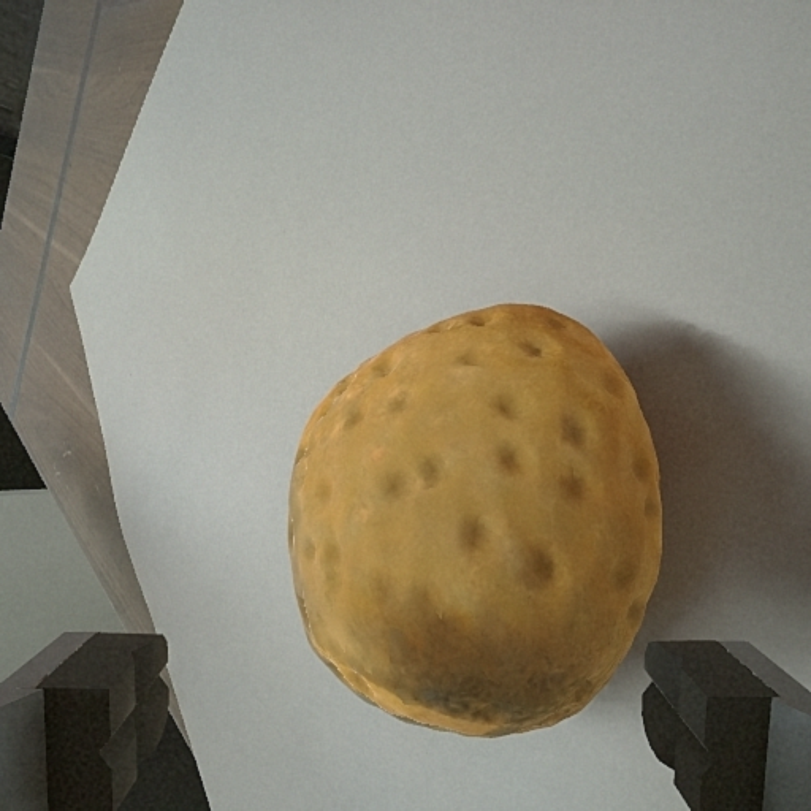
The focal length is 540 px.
### wrist cam: pixel (433,106) above or below the jaws' center line, how far
(in centimetres) A rough figure will do. Use signs: + is down.
-16

### Relative to the gripper, how far over to the left or right is pixel (222,195)? (in centimetres) A rough figure will do. Positive means right.
-11

### Give the straight-line distance between pixel (376,94) and the tool tip. (in centimetres) A rough figure will do.
24

